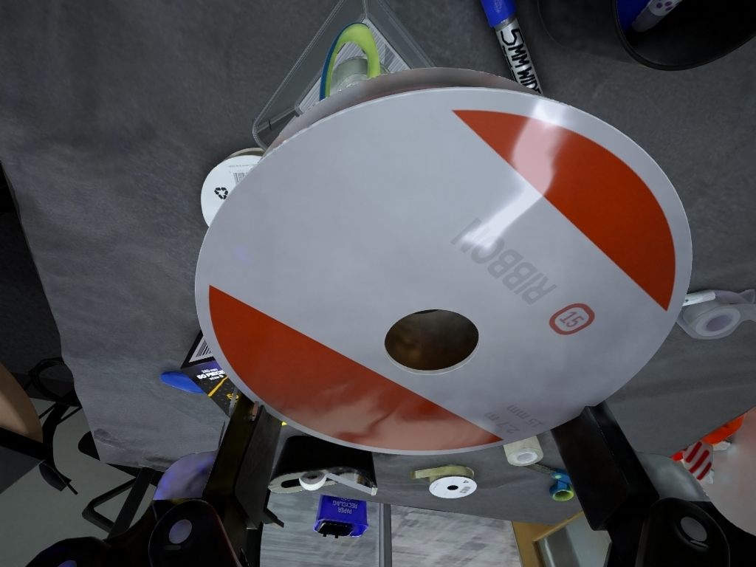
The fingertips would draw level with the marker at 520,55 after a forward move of 19.8 cm.
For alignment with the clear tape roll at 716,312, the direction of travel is right.
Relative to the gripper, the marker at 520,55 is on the right.
